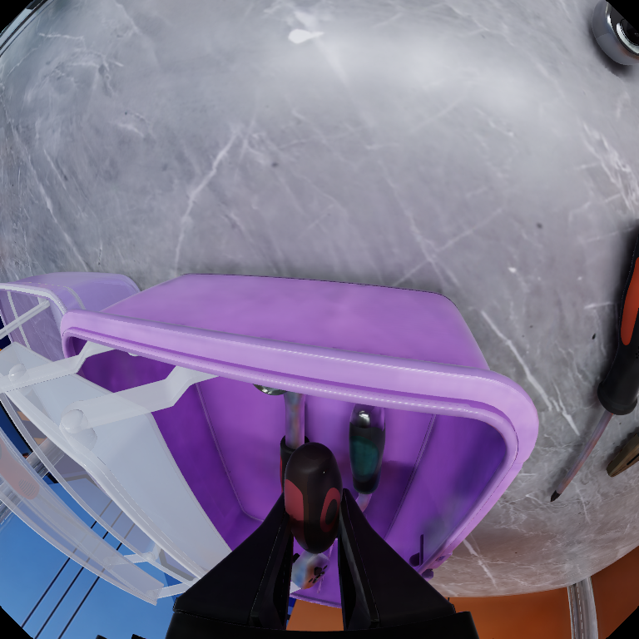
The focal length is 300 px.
Q: Tell me how far into the scene the black screwdriver at pixel (626, 371) sits, measured from the camera. Reply in plain English.
A: About 8.2 centimetres.
Q: Compute the depth of pixel (178, 146) in camera coordinates. Reply in plain English.
A: It's about 11.2 centimetres away.
Q: Depth of the silver ratchet wrench at pixel (364, 458) from the viewer? Reply in plain English.
A: 12.7 centimetres from the camera.
Q: Does pixel (517, 159) lie beyond 20 centimetres of the camera? Return a boolean.
A: false
Q: Taking 30 centimetres as the threshold, is pixel (428, 527) beyond it from the camera? Return a boolean.
A: false
